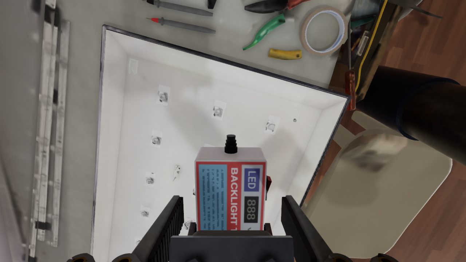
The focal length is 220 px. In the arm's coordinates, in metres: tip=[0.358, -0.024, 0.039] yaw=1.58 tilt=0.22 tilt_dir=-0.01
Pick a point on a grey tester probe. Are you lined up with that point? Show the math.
Grey tester probe: pixel (185, 8)
Where the gripper would land: (232, 178)
Error right in the picture ≈ -0.094 m
Error up in the picture ≈ 0.172 m
Picture right, in the arm's axes = (cos(yaw), sin(yaw)) = (cos(1.58), sin(1.58)) = (-0.009, 1.000)
Picture up, in the arm's axes = (-sin(yaw), cos(yaw)) = (-1.000, -0.009)
Move = error right · picture right + error up · picture up = -0.094 · (-0.009, 1.000) + 0.172 · (-1.000, -0.009) = (-0.171, -0.096) m
New position = tip + move = (0.358, -0.024) + (-0.171, -0.096) = (0.187, -0.120) m
Length of the move = √((-0.171)² + (-0.096)²) = 0.196 m
Lined up (within 0.02 m)? 0.196 ≥ 0.02, so no
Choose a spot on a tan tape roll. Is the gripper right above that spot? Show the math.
Tan tape roll: pixel (311, 15)
Where the gripper would land: (232, 178)
Error right in the picture ≈ 0.148 m
Error up in the picture ≈ 0.161 m
Picture right, in the arm's axes = (cos(yaw), sin(yaw)) = (cos(1.58), sin(1.58)) = (-0.009, 1.000)
Picture up, in the arm's axes = (-sin(yaw), cos(yaw)) = (-1.000, -0.009)
Move = error right · picture right + error up · picture up = 0.148 · (-0.009, 1.000) + 0.161 · (-1.000, -0.009) = (-0.162, 0.147) m
New position = tip + move = (0.358, -0.024) + (-0.162, 0.147) = (0.196, 0.123) m
Length of the move = √((-0.162)² + 0.147²) = 0.219 m
Lined up (within 0.02 m)? 0.219 ≥ 0.02, so no
